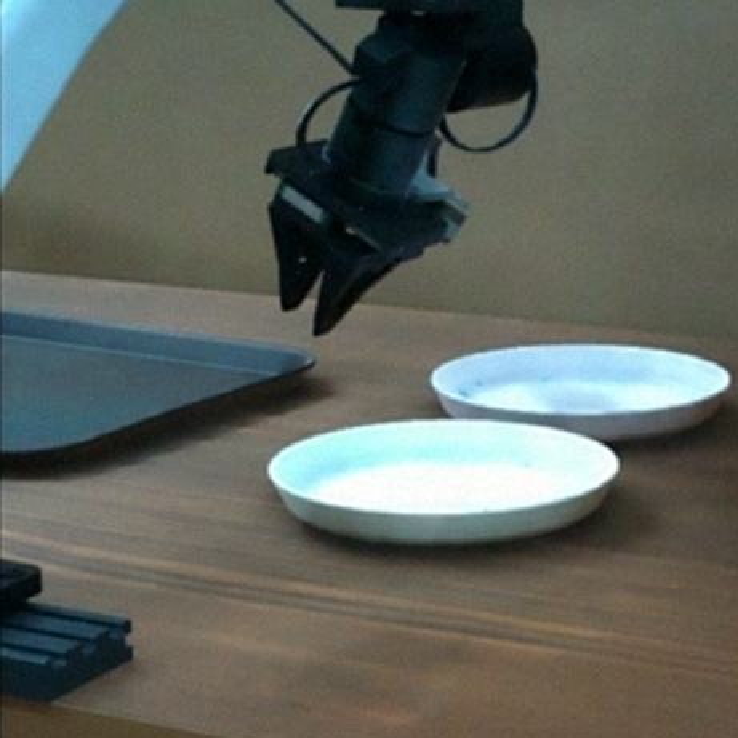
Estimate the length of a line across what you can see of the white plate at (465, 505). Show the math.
Actual span: about 18.4 cm
Edges: (275, 483), (609, 483)
Apparent span = 609 - 275 = 334 px
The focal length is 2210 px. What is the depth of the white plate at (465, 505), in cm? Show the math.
Distance from the camera = focal length * actual span / apparent span = 2210 * 18.4 / 334 = 121.7 cm
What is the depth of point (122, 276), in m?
1.832
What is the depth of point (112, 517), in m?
1.176
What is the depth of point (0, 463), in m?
1.256
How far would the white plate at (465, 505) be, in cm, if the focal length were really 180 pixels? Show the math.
Distance from the camera = focal length * actual span / apparent span = 180 * 18.4 / 334 = 9.9 cm
